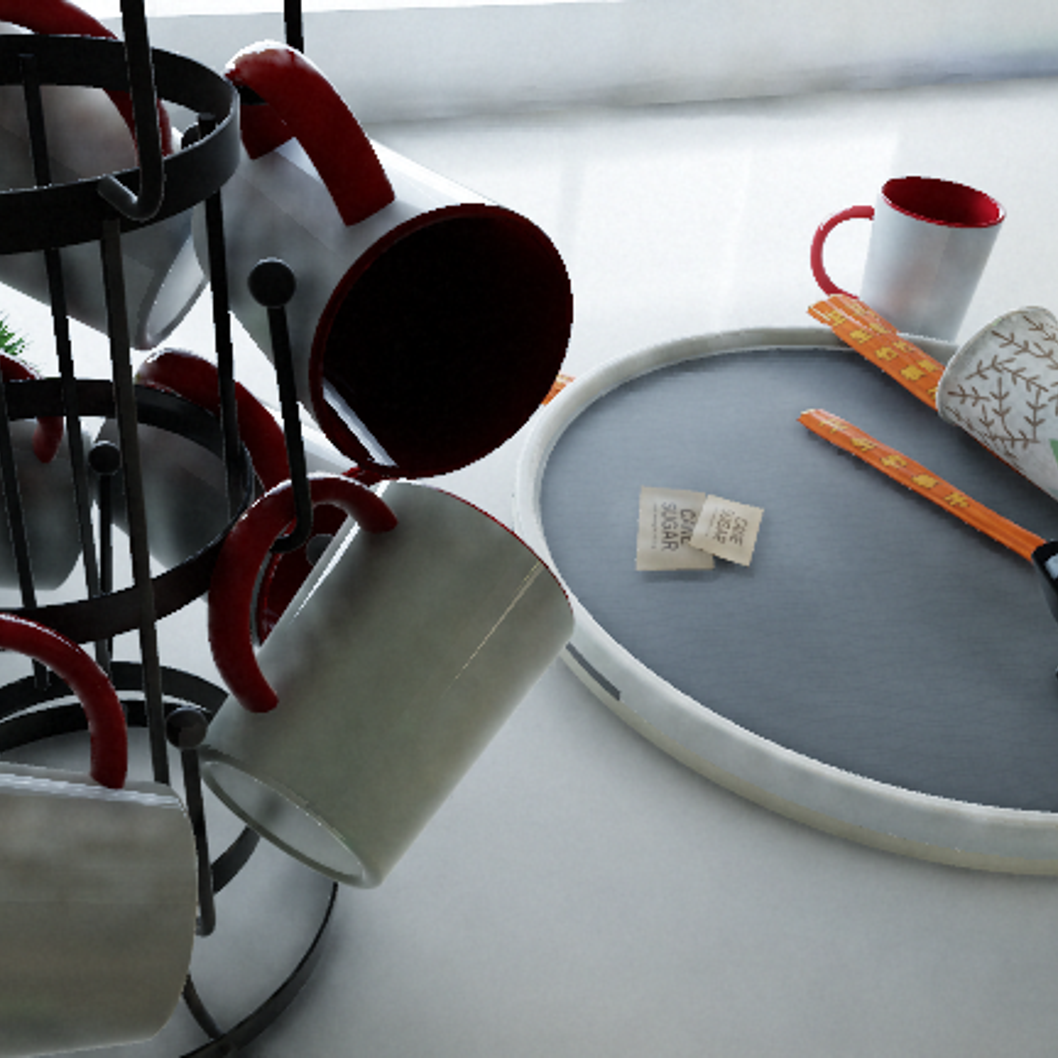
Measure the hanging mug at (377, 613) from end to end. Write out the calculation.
Actual span ~ 13.0 cm
Edges: (227, 809), (465, 499)
Span in the image = sqrt((465 - 227)**2 + (809 - 499)**2) = 391 px
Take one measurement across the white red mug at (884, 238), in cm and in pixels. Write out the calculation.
Actual span ~ 11.7 cm
Edges: (825, 215), (981, 278)
Span in the image = sqrt((981 - 825)**2 + (278 - 215)**2) = 168 px
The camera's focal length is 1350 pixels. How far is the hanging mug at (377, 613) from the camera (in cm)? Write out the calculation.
Distance from the camera = focal length * actual span / span in the image = 1350 * 13.0 / 391 = 44.9 cm
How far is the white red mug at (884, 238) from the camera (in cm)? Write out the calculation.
Distance from the camera = focal length * actual span / span in the image = 1350 * 11.7 / 168 = 94.0 cm
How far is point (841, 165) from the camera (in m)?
1.301
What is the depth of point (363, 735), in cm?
40.7
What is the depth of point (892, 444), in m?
0.840
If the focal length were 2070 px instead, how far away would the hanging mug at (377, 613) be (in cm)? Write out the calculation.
Distance from the camera = focal length * actual span / span in the image = 2070 * 13.0 / 391 = 68.8 cm
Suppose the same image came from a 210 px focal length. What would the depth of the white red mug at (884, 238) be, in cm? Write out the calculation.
Distance from the camera = focal length * actual span / span in the image = 210 * 11.7 / 168 = 14.6 cm
